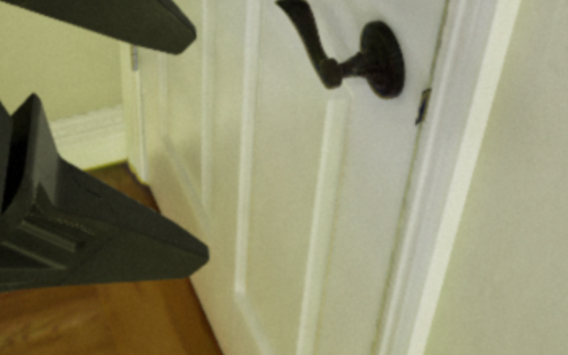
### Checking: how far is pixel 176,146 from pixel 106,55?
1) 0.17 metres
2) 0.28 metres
2)

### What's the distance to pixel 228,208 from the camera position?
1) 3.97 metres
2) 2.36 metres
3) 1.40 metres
3)

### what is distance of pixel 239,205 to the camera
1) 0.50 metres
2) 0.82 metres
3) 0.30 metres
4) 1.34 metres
4)

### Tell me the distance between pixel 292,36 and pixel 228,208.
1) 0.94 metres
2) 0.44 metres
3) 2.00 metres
2)

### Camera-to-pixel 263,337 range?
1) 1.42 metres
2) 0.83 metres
1)

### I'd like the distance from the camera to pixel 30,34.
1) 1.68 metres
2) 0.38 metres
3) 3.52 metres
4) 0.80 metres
1)

